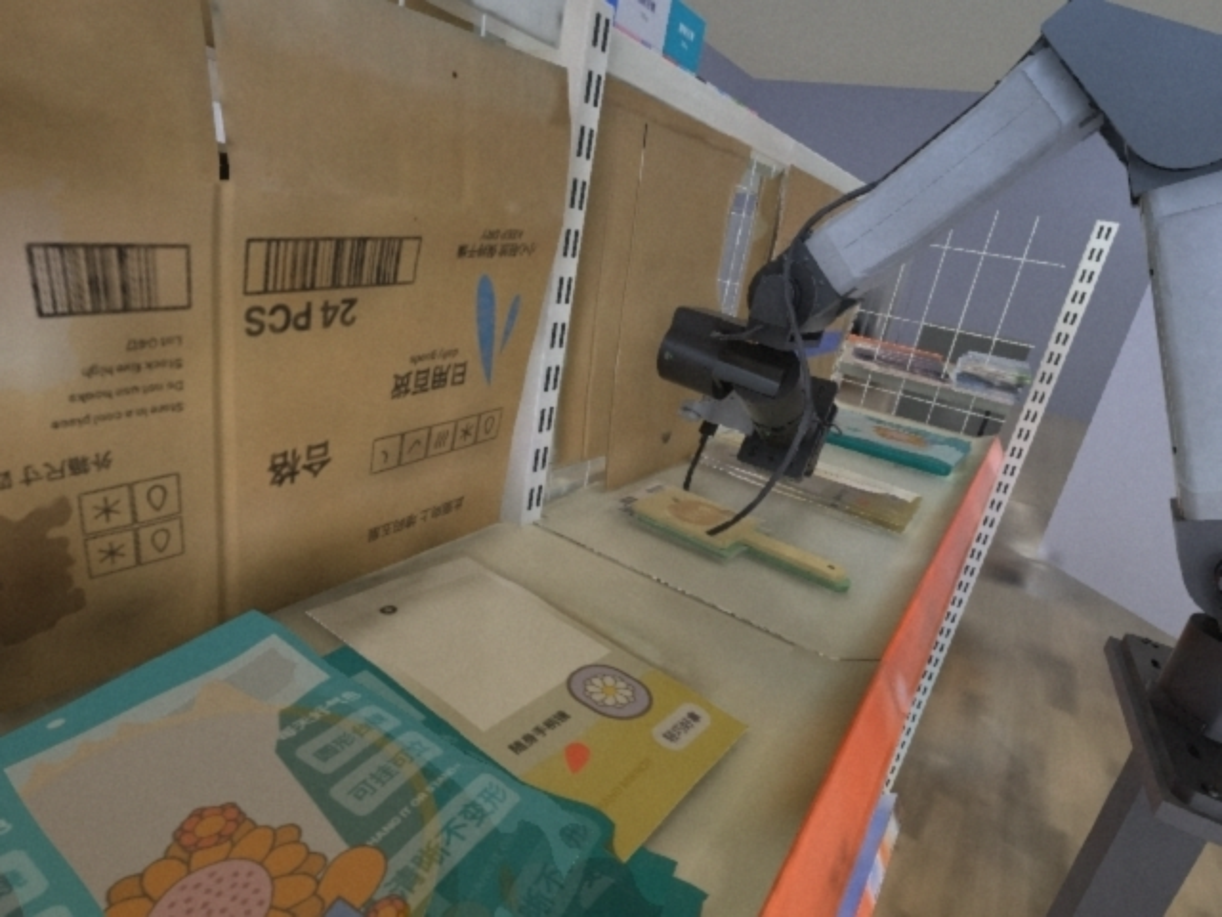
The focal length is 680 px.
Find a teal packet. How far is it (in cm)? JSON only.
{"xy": [529, 887], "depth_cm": 24.2}
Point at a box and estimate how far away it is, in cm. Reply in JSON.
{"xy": [688, 46], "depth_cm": 71.9}
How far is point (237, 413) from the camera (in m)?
0.317
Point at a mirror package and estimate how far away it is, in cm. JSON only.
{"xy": [543, 692], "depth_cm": 35.6}
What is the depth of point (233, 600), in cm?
36.2
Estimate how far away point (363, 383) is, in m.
0.369
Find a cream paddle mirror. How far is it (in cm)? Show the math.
Pixel: (688, 512)
Edges: (628, 489), (845, 575)
Span in the image = √((845 − 628)² + (575 − 489)²) = 233 px
Real span ≈ 20.0 cm
Depth = focal length × real span / span in the image = 680 × 20.0 / 233 = 58.4 cm
